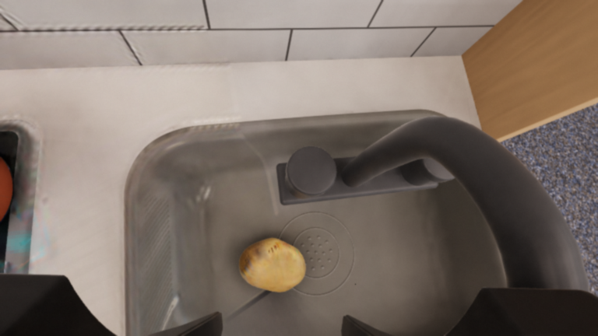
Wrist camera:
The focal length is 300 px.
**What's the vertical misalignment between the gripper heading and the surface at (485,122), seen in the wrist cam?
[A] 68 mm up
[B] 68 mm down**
A

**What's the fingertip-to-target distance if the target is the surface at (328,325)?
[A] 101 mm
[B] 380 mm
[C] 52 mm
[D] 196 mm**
A

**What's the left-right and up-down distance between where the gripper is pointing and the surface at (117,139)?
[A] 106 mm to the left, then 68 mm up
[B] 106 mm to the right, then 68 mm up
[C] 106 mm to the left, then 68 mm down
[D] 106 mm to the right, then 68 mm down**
A

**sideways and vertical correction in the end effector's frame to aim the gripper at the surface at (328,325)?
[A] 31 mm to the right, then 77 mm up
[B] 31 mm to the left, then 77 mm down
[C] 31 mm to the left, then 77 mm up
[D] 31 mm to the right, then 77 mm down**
D

